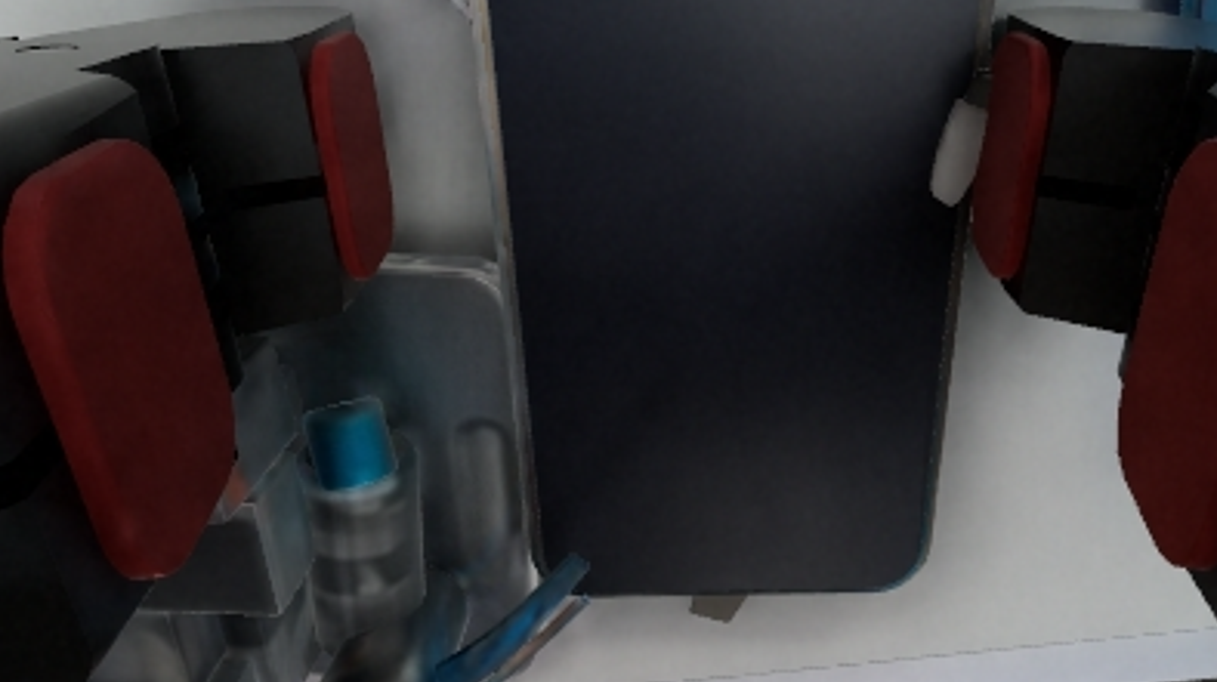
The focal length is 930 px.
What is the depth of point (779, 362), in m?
0.18
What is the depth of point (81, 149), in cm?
7.3
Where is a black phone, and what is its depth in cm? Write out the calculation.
Position in the image: (696, 63)
Edges: (482, 111), (951, 111)
Span in pixels = 951 − 482 = 469 px
Real span ≈ 7.9 cm
Depth = focal length × real span / span in pixels = 930 × 7.9 / 469 = 15.7 cm
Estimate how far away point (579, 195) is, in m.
0.16
